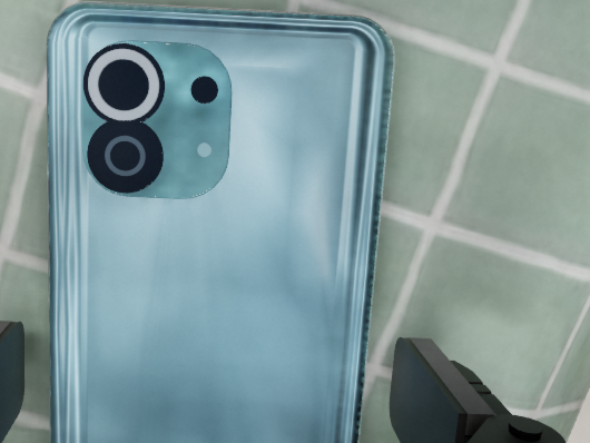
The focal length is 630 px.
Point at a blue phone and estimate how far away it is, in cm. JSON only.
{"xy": [169, 267], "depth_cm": 14.1}
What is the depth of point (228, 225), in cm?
14.0
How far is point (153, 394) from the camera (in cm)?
14.7
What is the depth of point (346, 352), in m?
0.15
